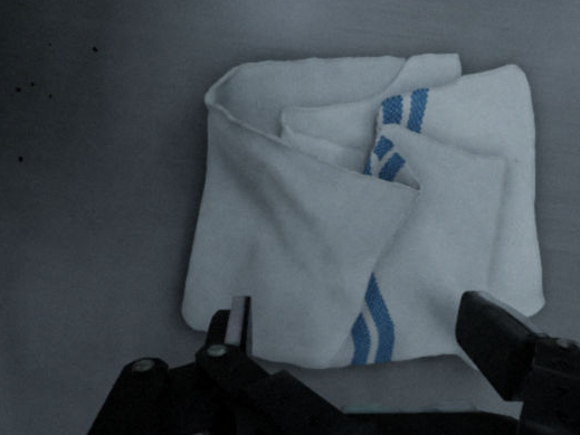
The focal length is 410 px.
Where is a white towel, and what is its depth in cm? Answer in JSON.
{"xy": [383, 181], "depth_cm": 18.8}
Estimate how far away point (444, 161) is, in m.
0.212
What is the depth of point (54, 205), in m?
0.239
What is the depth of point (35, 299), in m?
0.255
